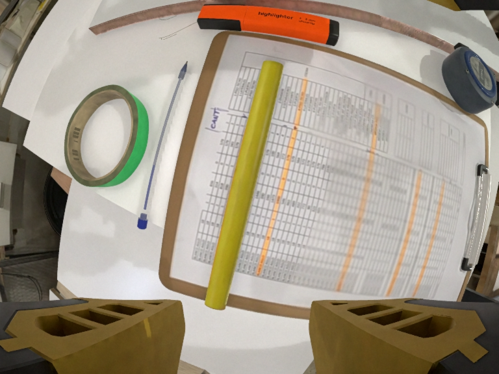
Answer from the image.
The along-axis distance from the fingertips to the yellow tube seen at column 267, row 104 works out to 9 cm.
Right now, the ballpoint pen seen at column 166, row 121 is 15 cm from the gripper tips.
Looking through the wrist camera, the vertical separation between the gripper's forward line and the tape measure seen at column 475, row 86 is 14 cm up.
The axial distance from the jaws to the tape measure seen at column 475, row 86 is 5 cm.
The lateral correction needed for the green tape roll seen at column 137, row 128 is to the left.
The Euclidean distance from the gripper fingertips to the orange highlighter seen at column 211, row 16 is 21 cm.
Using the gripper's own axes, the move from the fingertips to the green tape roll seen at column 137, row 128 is 8 cm left, 9 cm up and 8 cm forward.
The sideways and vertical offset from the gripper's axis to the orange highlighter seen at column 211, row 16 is 3 cm left and 19 cm up.
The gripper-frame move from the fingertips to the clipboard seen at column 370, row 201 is 9 cm right, 3 cm up and 9 cm forward.
